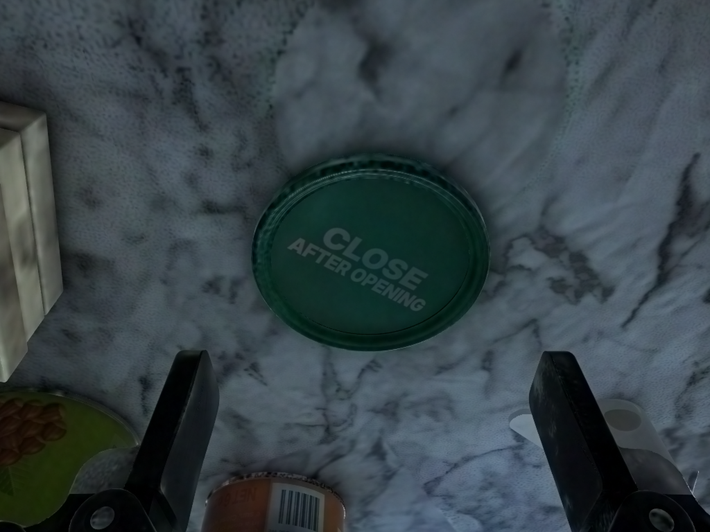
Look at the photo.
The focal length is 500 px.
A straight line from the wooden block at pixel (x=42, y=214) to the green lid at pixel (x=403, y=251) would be 12 cm long.
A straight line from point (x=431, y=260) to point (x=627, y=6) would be 10 cm long.
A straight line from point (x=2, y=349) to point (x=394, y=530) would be 26 cm long.
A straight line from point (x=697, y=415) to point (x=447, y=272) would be 17 cm long.
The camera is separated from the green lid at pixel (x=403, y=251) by 18 cm.
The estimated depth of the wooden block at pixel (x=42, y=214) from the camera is 17 cm.
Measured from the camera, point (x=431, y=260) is 18 cm away.
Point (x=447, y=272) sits 19 cm from the camera.
